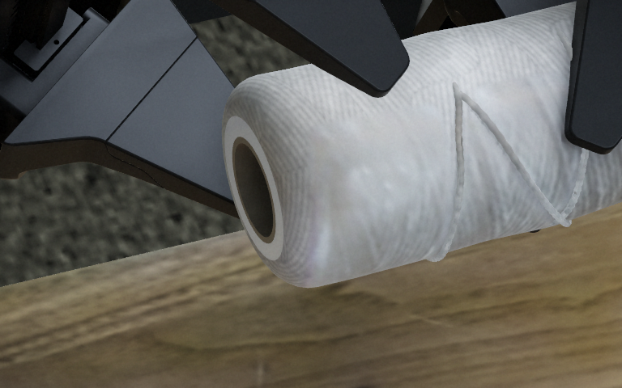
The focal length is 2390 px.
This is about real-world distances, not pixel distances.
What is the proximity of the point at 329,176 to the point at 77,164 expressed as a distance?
1.431 metres

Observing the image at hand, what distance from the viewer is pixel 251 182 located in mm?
549

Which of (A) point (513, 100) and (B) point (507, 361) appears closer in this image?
(A) point (513, 100)

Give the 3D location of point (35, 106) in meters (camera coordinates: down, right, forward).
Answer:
(-0.021, -0.067, 0.583)

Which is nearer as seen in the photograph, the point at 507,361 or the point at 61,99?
the point at 61,99

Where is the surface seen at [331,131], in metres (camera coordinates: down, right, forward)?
(-0.014, 0.004, 0.520)

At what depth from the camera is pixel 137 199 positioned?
75.48 inches

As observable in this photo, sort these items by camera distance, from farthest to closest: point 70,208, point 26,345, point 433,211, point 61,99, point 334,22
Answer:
1. point 70,208
2. point 26,345
3. point 61,99
4. point 433,211
5. point 334,22

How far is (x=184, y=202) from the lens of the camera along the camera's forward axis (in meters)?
1.920

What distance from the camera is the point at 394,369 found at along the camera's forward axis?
73.5cm

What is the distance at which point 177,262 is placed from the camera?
2.475ft

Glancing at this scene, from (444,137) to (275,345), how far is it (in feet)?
0.732

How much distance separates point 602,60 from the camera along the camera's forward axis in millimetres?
531

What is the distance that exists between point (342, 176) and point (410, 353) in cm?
23.0

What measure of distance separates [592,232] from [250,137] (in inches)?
10.79

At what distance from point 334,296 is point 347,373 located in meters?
0.030

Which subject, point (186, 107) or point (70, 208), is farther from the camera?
point (70, 208)

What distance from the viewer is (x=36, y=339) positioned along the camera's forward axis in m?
0.729

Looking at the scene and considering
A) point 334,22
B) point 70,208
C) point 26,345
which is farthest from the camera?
point 70,208

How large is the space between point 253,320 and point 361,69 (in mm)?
258

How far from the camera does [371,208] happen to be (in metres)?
0.522

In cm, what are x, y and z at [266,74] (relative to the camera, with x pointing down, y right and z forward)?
(-2.7, -1.0, 53.5)

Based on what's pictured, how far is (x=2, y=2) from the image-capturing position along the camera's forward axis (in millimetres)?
551
